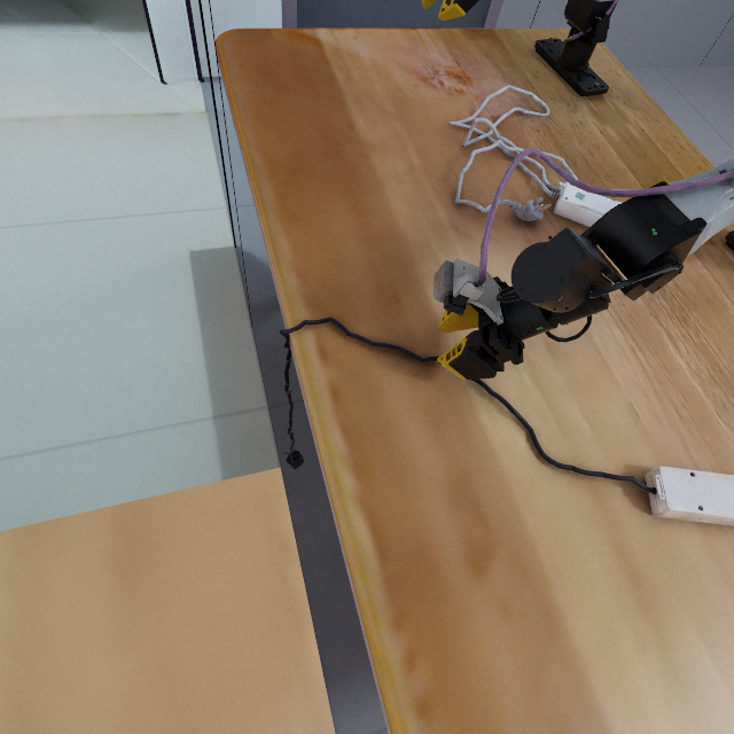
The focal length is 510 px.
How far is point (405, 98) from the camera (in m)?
0.983
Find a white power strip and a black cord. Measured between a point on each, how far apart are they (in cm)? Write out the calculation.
White power strip: at (701, 497), depth ≈ 59.3 cm
Black cord: at (297, 460), depth ≈ 105.5 cm
Difference in the image plane ≈ 55.1 cm
Depth difference = 105.5 − 59.3 = 46.2 cm
Total distance = √(difference in the image plane² + depth difference²) = √(55.1² + 46.2²) = 71.9 cm
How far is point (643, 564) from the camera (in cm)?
57.3
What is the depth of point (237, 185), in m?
1.854
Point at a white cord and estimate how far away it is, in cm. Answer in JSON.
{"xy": [460, 123], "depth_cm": 95.2}
